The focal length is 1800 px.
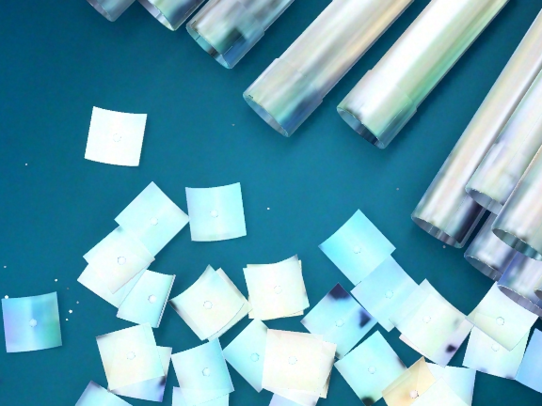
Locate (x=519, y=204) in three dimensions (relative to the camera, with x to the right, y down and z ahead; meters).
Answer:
(0.060, 0.000, 0.434)

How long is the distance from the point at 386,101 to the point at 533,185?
4.9 cm

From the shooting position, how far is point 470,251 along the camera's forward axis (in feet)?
1.505

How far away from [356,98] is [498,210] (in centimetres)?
4.7

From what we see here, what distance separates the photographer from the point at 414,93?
46.6cm

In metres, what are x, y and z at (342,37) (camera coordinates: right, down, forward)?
(0.018, -0.043, 0.467)

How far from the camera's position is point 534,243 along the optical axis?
0.432 meters

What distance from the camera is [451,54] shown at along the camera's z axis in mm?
468

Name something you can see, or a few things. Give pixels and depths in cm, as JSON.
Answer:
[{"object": "thin pale blue square", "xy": [342, 310], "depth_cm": 46.8}, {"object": "thin white square", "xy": [119, 138], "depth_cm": 47.9}]

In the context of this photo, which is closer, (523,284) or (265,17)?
(523,284)

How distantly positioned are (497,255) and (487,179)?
0.83 inches

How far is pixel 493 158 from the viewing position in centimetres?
44.9

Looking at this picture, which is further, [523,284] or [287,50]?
[287,50]

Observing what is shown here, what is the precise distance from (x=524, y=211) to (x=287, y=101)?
7.1cm

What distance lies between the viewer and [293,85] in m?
0.465

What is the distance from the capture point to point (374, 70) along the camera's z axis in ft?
1.534

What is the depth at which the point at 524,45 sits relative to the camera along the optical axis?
0.468 m
